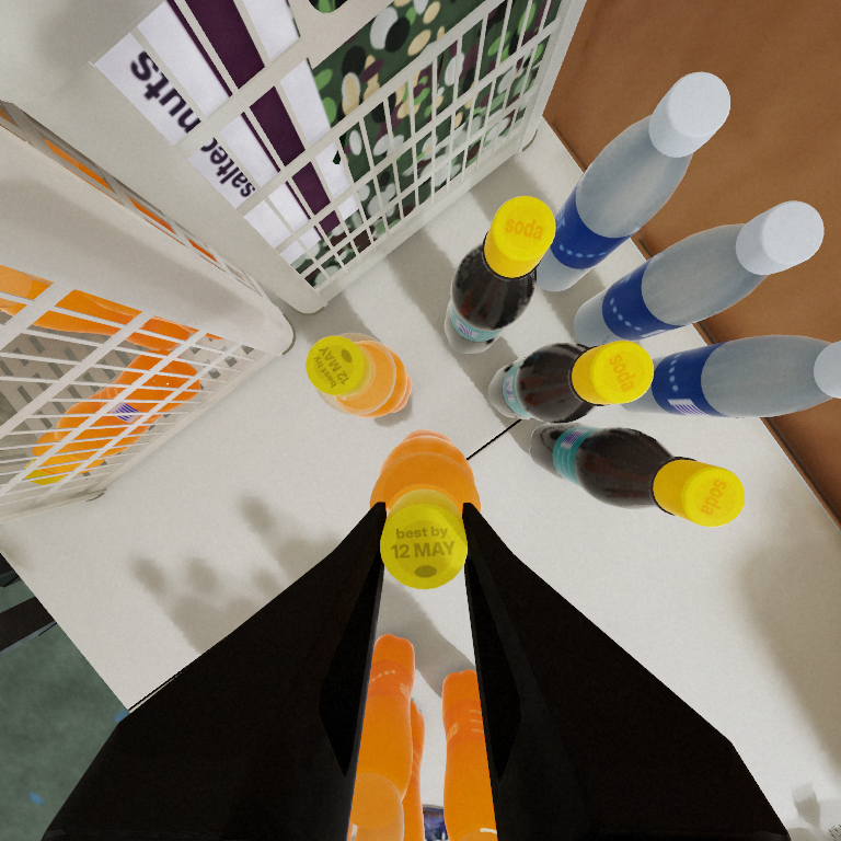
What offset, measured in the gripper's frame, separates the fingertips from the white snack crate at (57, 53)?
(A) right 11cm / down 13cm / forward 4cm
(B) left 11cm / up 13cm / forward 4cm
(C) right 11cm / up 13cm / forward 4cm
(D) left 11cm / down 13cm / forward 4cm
(B) left 11cm / up 13cm / forward 4cm
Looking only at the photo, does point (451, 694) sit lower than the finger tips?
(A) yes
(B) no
(A) yes
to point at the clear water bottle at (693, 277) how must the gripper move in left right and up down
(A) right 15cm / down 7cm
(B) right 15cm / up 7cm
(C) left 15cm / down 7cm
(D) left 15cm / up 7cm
(B) right 15cm / up 7cm
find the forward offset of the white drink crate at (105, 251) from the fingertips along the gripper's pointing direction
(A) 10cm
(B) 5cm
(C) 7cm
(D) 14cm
(C) 7cm
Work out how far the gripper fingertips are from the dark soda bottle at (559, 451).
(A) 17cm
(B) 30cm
(A) 17cm
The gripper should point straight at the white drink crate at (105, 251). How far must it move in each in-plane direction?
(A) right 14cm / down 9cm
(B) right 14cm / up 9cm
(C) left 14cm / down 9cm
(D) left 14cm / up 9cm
(D) left 14cm / up 9cm
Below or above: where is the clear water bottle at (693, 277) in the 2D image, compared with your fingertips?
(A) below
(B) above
(B) above
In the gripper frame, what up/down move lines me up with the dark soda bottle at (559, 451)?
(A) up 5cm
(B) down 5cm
(B) down 5cm
